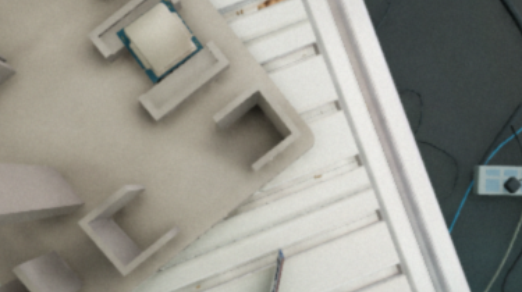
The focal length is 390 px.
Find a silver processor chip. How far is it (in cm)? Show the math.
Pixel: (166, 39)
Endpoints: (141, 15), (178, 65)
Apparent span = sqrt((178 - 141)^2 + (65 - 15)^2) = 62 px
Actual span: about 3.5 cm
Distance from the camera = focal length * actual span / apparent span = 390 * 3.5 / 62 = 22.0 cm
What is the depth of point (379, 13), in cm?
105.2
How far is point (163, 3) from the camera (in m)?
0.232
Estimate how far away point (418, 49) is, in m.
1.061
